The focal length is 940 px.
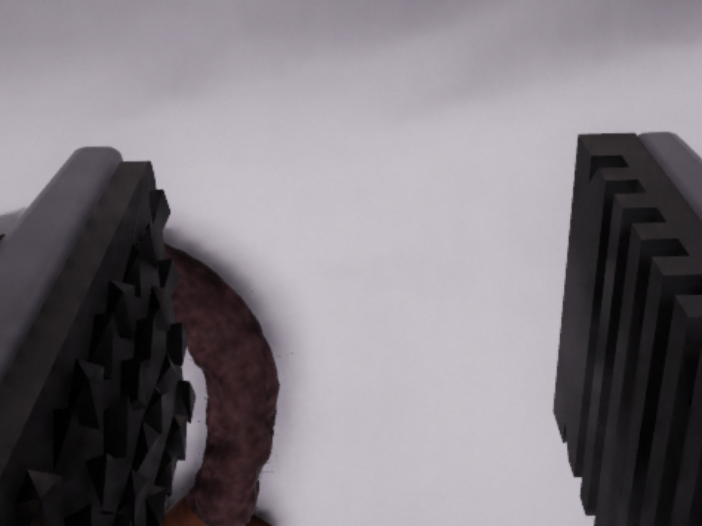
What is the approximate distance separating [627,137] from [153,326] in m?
0.034

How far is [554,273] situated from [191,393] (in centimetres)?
6.5

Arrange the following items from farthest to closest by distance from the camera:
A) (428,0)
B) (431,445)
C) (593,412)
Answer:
(431,445)
(428,0)
(593,412)

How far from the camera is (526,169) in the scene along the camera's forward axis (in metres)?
0.119

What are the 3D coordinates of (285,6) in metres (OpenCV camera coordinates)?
(-0.008, -0.030, 0.113)

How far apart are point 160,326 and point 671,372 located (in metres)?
0.034

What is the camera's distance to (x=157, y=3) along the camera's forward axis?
11.3cm

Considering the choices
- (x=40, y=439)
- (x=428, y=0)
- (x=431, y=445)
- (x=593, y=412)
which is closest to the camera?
(x=40, y=439)

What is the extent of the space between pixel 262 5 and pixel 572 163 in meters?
0.043

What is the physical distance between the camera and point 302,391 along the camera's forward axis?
130mm

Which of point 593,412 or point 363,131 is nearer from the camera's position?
point 593,412

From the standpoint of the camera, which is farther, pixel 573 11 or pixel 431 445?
pixel 431 445

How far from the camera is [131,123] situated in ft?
0.386

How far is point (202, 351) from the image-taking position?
117mm

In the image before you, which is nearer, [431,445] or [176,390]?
[176,390]

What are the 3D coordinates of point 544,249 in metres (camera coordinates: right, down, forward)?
(0.025, -0.002, 0.123)

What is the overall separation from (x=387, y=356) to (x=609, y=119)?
4.3 centimetres

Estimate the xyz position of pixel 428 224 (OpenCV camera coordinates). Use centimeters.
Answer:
(1.0, -0.5, 12.2)

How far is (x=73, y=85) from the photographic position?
11.6 centimetres

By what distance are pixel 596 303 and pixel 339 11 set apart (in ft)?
0.206

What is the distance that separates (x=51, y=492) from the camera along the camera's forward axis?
0.040 m

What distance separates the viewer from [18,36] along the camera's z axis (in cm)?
11.4

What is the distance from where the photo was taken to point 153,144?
0.389ft
